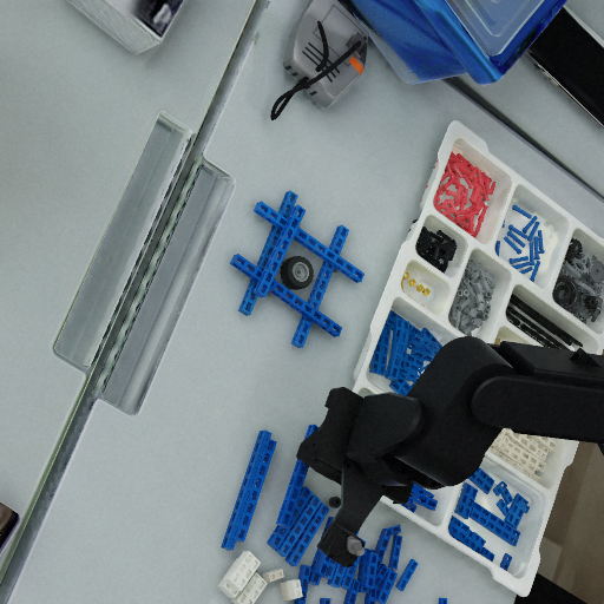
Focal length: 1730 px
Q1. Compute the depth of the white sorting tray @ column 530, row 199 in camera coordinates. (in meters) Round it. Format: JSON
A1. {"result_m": 1.8}

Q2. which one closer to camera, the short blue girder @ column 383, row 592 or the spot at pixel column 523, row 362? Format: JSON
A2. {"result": "spot at pixel column 523, row 362"}

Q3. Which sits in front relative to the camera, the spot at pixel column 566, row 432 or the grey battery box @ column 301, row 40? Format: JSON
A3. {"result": "spot at pixel column 566, row 432"}

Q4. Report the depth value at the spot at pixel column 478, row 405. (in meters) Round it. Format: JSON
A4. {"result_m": 1.3}

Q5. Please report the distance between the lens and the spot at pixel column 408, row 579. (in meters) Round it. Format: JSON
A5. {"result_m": 1.6}

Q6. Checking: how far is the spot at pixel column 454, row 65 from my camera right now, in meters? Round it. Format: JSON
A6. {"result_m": 1.6}

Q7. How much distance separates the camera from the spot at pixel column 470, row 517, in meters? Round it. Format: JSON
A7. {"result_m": 1.7}

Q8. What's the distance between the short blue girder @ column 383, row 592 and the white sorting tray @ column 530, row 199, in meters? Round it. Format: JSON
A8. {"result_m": 0.4}

